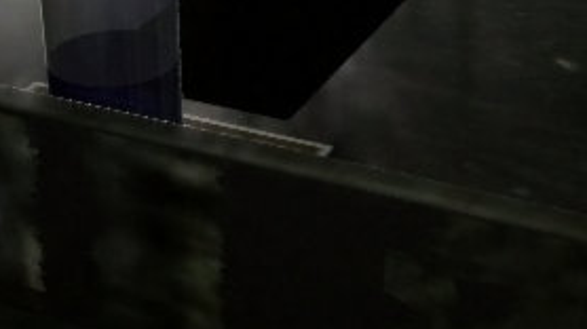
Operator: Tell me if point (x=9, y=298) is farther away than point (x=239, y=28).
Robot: no
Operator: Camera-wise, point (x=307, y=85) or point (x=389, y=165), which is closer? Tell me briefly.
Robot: Point (x=389, y=165), I think.
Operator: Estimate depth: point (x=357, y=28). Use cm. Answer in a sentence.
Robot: Its depth is about 105.0 cm.
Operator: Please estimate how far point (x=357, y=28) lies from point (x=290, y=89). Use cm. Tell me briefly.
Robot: Straight line: 8.8 cm.
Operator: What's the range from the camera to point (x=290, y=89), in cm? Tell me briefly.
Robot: Around 110.2 cm.
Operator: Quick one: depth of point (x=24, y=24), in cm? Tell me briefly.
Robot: About 83.0 cm from the camera.
